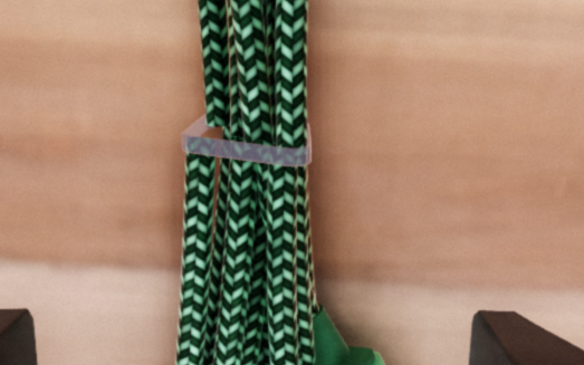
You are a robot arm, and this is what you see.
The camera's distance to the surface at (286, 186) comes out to 10.8 cm.
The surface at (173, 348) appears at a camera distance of 13.3 cm.
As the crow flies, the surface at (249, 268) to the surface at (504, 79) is 4.4 cm.
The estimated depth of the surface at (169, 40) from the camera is 11.9 cm.
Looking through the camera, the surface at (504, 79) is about 11.9 cm away.
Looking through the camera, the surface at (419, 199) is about 12.4 cm away.
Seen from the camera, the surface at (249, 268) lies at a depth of 11.6 cm.
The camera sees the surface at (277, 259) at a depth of 11.1 cm.
